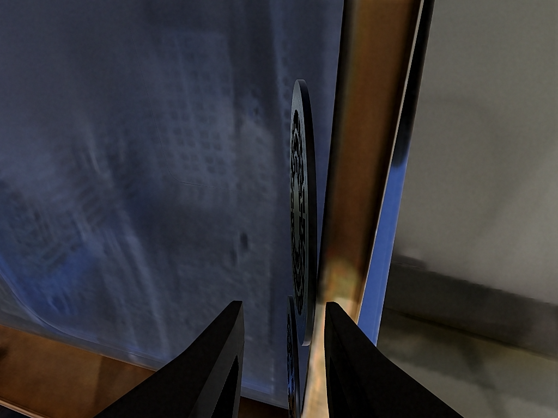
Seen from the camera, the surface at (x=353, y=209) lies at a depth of 0.12 meters.
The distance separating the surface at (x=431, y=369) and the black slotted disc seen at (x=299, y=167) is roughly 0.66 meters.
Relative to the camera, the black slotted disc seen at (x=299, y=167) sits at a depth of 0.14 meters.
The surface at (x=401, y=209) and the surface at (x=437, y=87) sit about 0.16 meters from each other.
